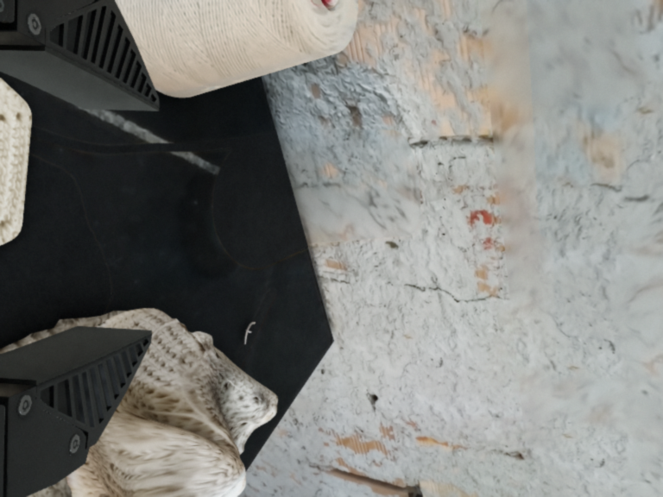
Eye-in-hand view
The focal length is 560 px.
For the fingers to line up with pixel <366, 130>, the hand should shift 78 mm right.
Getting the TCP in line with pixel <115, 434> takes 86 mm left and 142 mm down.
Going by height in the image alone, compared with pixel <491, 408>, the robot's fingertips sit higher.
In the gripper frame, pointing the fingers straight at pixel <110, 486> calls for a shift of 73 mm left and 161 mm down.
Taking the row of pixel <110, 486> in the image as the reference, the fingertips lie above it.
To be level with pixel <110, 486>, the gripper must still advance 128 mm.
